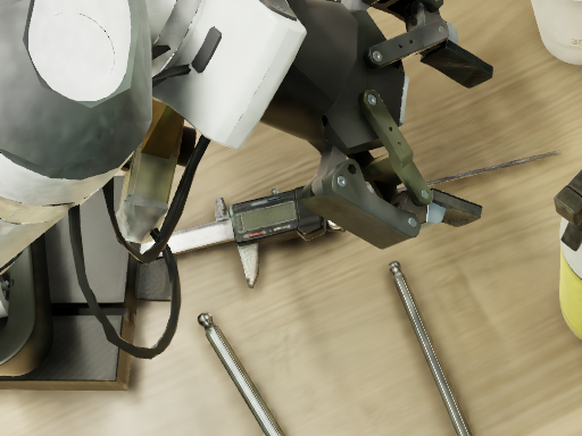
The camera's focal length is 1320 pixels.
Q: Let me know whether the spot at column 146, row 99 is farther from the camera than 40 cm.
A: Yes
Q: What's the depth of the spot at column 124, row 260 in this frame? I need it in cm.
A: Roughly 88.5 cm.
Q: Any idea how far the spot at column 555, row 122 is from the spot at column 491, row 225? I need it in cm.
A: It's about 8.6 cm.
Q: Could you estimate how far the spot at column 380, row 359 is from the camera? I need it in cm.
A: 85.2 cm.
Q: Distance of the spot at column 380, row 359 relative to the spot at column 124, row 260? I need it in cm.
A: Best guess: 18.4 cm.
Q: Estimate the distance between the camera and the spot at column 256, row 367. I need it in cm.
A: About 86.7 cm.
Q: Please verify whether the lens is less than 40 cm from the spot at column 383, row 299.
A: No
